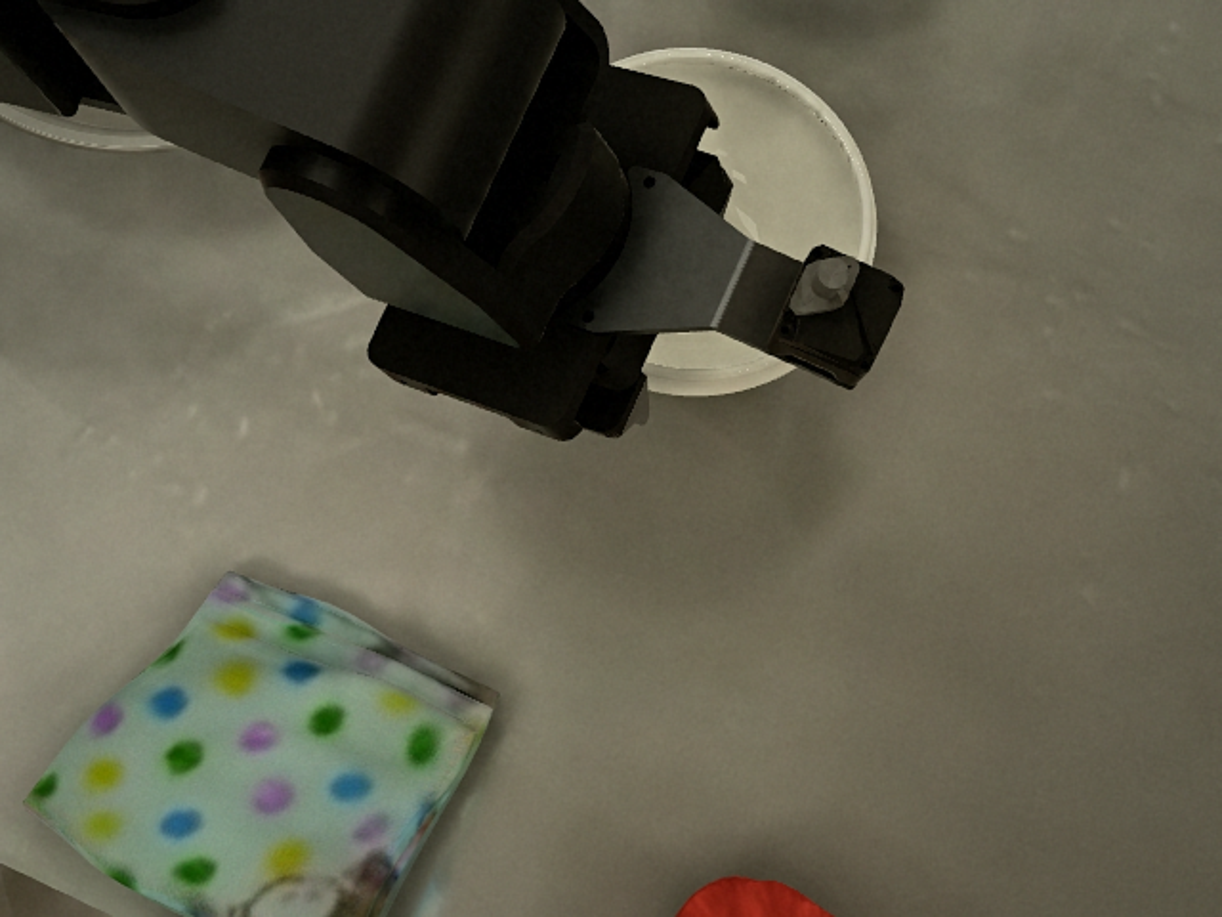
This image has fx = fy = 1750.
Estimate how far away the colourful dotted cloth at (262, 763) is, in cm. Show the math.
Real size ≈ 10.8 cm
Opposite edges: (120, 687), (421, 848)
Size in the image = √((421 - 120)² + (848 - 687)²) = 341 px
Distance from the camera = focal length · real size / size in the image = 1750 · 10.8 / 341 = 55.4 cm
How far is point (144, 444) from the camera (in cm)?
60.3
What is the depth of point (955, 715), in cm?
58.5
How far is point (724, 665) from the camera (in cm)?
58.7
